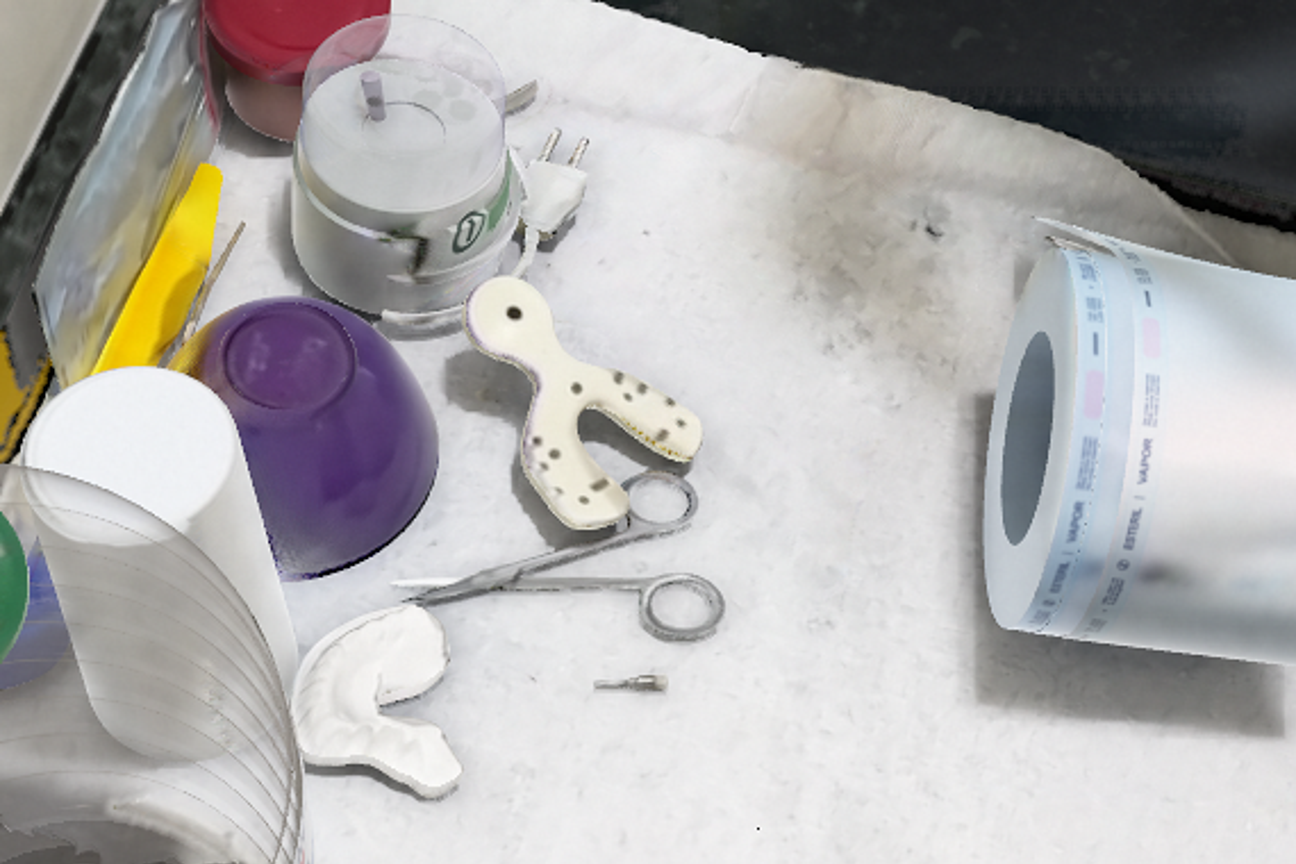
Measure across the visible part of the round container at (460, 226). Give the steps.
Actual size ≈ 10.5 cm
Edges: (293, 226), (563, 226)
Size in pixels = 563 − 293 = 270 px
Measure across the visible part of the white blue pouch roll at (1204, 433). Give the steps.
Actual size ≈ 13.2 cm
Edges: (1165, 649), (1235, 268)
Size in pixels = √((1235 − 1165)² + (649 − 268)²) = 387 px
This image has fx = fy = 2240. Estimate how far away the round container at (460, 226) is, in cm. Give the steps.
Distance = focal length × actual size / size in pixels = 2240 × 10.5 / 270 = 87.1 cm
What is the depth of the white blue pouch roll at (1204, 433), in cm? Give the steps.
Distance = focal length × actual size / size in pixels = 2240 × 13.2 / 387 = 76.4 cm
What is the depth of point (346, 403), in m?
0.78
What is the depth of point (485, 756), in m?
0.78
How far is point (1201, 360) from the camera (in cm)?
72.7
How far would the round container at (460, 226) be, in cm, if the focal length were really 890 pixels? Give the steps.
Distance = focal length × actual size / size in pixels = 890 × 10.5 / 270 = 34.6 cm
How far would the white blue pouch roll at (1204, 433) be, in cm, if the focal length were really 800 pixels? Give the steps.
Distance = focal length × actual size / size in pixels = 800 × 13.2 / 387 = 27.3 cm
